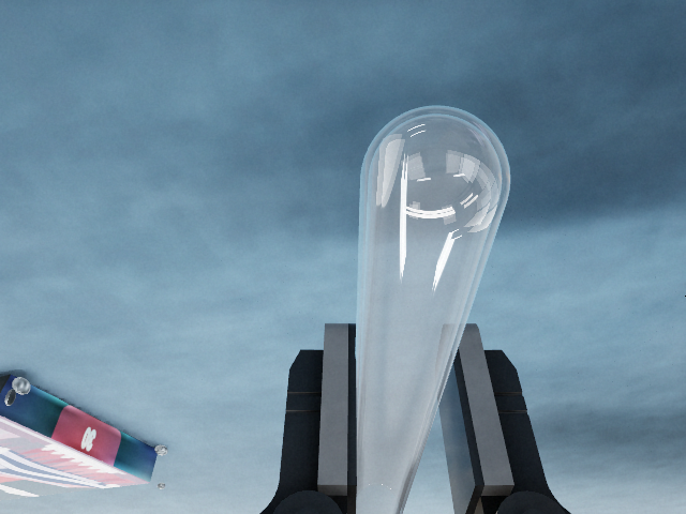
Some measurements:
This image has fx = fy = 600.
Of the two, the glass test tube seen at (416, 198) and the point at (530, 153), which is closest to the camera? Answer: The glass test tube seen at (416, 198), by the look of it.
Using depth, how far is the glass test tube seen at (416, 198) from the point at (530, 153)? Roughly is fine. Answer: About 3in, straight-line.
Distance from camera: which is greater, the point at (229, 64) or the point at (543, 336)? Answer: The point at (543, 336) is the farther one.
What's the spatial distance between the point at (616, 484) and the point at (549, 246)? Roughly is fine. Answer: Straight line: 10in.
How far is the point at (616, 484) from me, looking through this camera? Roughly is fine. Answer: The depth is 14in.
